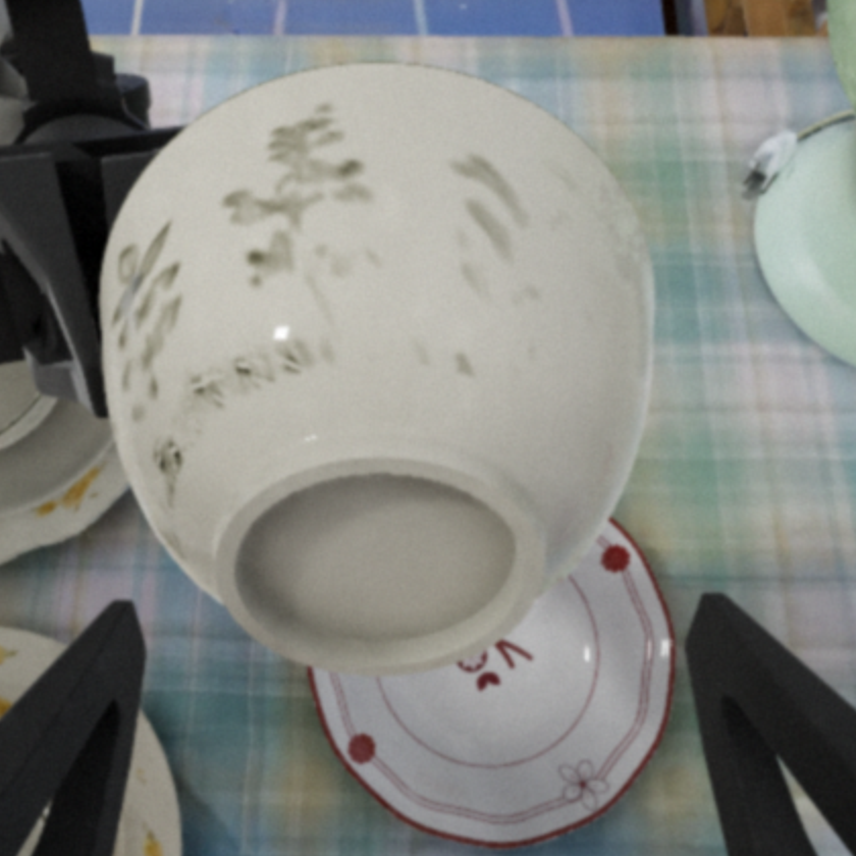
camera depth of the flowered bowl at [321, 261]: 13.2 cm
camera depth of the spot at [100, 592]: 44.9 cm
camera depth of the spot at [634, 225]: 17.4 cm
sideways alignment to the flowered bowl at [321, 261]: left: 1.5 cm
